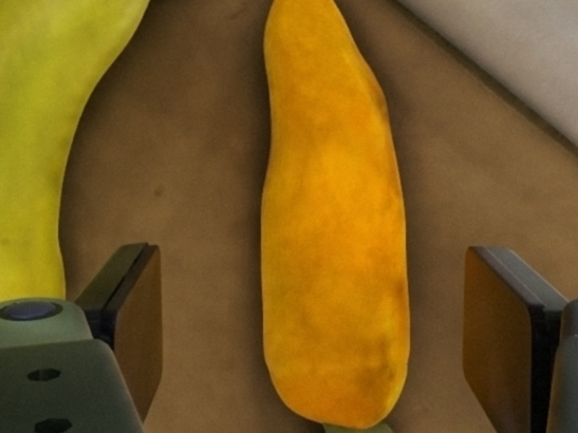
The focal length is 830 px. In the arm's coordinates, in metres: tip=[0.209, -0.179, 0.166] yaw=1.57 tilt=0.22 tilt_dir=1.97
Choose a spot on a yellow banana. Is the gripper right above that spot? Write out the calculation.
Yellow banana: at (7, 167)
Going straight down, the gripper lands at: (245, 252)
Offset right in the picture ~ -0.054 m
Offset up in the picture ~ 0.023 m
Picture right, in the arm's axes = (cos(yaw), sin(yaw)) = (cos(1.57), sin(1.57)) = (0.001, 1.000)
Picture up, in the arm's axes = (-sin(yaw), cos(yaw)) = (-1.000, 0.001)
Move = offset right * picture right + offset up * picture up = -0.054 * (0.001, 1.000) + 0.023 * (-1.000, 0.001) = (-0.023, -0.054) m
Goal = tip + move = (0.209, -0.179) + (-0.023, -0.054) = (0.186, -0.233) m
Length of the move = sqrt((-0.023)**2 + (-0.054)**2) = 0.059 m
Lined up (within 0.02 m)? 0.059 >= 0.02, so no
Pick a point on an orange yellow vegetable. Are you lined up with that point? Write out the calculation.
Orange yellow vegetable: at (361, 312)
Going straight down, the gripper lands at: (245, 252)
Offset right in the picture ~ 0.020 m
Offset up in the picture ~ -0.009 m
Picture right, in the arm's axes = (cos(yaw), sin(yaw)) = (cos(1.57), sin(1.57)) = (0.001, 1.000)
Picture up, in the arm's axes = (-sin(yaw), cos(yaw)) = (-1.000, 0.001)
Move = offset right * picture right + offset up * picture up = 0.020 * (0.001, 1.000) + (-0.009) * (-1.000, 0.001) = (0.009, 0.020) m
Goal = tip + move = (0.209, -0.179) + (0.009, 0.020) = (0.218, -0.159) m
Length of the move = sqrt(0.009**2 + 0.020**2) = 0.022 m
Lined up (within 0.02 m)? 0.022 >= 0.02, so no
